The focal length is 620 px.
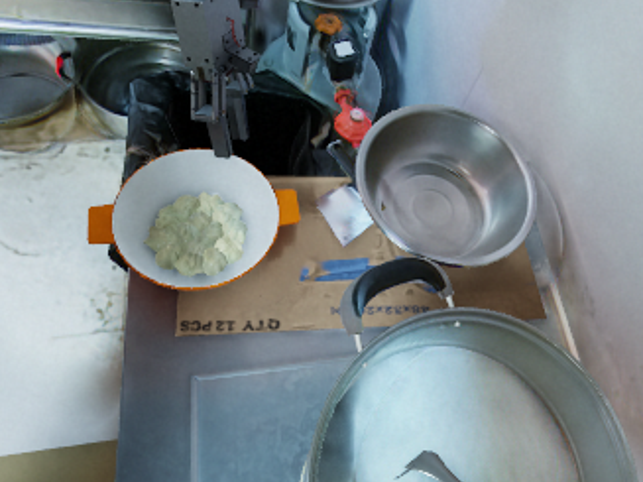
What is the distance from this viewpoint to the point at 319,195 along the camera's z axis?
936 mm

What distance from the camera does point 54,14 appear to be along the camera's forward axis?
1.26 metres

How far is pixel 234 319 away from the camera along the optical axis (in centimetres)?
84.1

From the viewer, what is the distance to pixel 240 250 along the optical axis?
2.846 ft

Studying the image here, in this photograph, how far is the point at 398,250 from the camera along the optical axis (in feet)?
3.00

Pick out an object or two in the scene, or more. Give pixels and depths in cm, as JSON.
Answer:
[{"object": "flat silvery square", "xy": [333, 209], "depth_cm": 92.5}, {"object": "orange white bowl", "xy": [128, 203], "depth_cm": 84.3}, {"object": "empty steel bowl", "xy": [472, 185], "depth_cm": 97.2}]

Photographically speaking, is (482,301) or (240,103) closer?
(240,103)

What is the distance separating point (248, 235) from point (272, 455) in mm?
280

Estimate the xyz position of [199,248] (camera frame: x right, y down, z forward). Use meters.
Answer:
(-0.150, 0.004, 0.854)

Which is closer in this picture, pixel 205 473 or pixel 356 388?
pixel 356 388

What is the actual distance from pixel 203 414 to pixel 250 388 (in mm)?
58

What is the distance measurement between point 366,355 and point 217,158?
407 millimetres

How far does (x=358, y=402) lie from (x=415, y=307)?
0.872 feet

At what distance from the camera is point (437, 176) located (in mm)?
980

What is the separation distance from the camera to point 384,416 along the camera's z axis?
633 mm

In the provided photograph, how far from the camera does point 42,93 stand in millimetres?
1882

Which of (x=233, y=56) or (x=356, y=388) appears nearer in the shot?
(x=356, y=388)

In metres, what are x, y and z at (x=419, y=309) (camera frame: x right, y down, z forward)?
(0.144, 0.093, 0.877)
